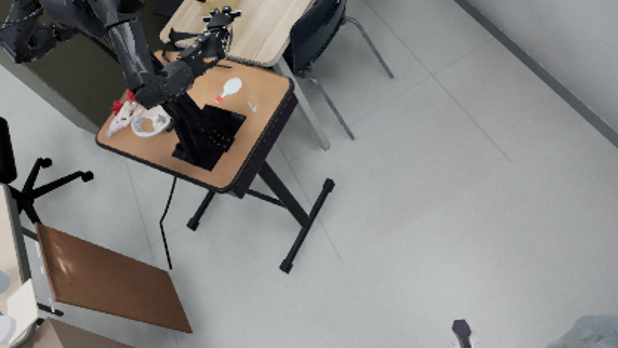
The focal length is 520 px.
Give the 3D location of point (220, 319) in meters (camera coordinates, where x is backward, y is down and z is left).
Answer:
(-2.236, 0.625, 0.383)

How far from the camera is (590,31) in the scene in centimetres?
179.4

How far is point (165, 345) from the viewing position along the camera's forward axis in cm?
225.9

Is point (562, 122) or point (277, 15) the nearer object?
point (277, 15)

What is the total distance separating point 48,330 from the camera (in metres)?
1.594

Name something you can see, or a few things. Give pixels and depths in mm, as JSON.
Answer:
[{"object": "chair", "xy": [322, 15], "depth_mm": 1925}]

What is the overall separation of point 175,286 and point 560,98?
1872 millimetres

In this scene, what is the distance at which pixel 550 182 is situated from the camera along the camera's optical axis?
6.775 ft

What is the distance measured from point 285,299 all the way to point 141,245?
0.846 meters

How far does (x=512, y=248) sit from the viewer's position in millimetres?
1993

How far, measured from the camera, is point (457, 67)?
8.088ft

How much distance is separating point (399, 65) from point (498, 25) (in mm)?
475

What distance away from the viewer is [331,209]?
231.8 cm

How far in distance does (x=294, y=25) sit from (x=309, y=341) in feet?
3.963

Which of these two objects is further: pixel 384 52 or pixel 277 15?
pixel 384 52

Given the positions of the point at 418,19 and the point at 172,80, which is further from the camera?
the point at 418,19

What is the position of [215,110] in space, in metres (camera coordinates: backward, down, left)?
(-1.793, -0.221, 0.324)

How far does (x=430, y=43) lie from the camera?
101.73 inches
